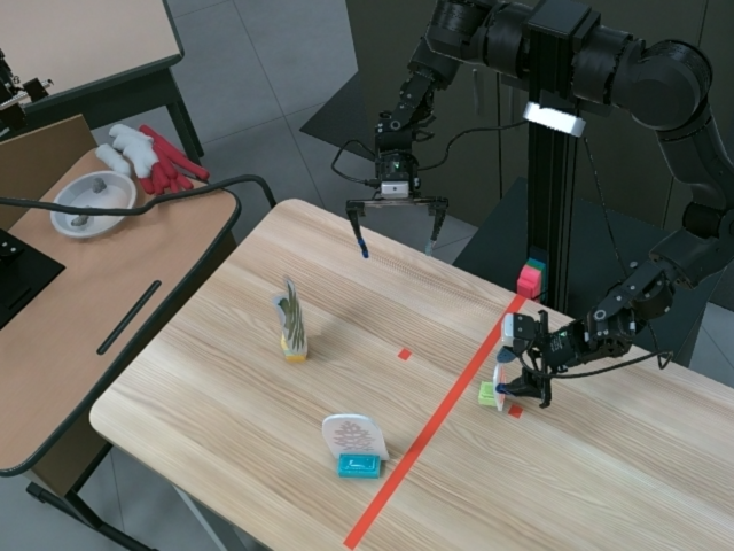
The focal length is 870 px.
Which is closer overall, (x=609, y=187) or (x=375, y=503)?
(x=375, y=503)

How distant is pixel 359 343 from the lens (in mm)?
1536

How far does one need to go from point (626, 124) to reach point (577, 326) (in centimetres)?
85.0

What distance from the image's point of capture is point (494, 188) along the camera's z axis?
2.396m

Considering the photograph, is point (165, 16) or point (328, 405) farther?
point (165, 16)

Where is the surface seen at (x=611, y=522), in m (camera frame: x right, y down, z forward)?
(0.361, 0.364, 1.279)

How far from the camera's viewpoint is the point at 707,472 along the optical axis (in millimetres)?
1305

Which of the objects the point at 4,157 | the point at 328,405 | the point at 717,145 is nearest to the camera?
the point at 717,145

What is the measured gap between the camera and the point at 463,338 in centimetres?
151.2

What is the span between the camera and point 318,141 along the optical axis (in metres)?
2.976

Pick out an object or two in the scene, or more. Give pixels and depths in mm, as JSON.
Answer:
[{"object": "fern-like leaf card", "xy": [367, 444], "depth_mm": 1349}, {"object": "translucent leaf card", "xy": [290, 332], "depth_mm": 1436}, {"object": "small maple leaf card", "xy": [491, 400], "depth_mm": 1389}]

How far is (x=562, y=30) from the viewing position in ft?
3.738

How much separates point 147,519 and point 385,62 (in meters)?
1.332

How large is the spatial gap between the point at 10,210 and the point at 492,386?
1315mm

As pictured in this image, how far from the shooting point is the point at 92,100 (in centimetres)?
209.6

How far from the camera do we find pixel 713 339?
2293 mm

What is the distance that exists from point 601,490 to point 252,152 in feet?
6.516

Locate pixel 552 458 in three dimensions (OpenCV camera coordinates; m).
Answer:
(0.289, 0.285, 1.353)
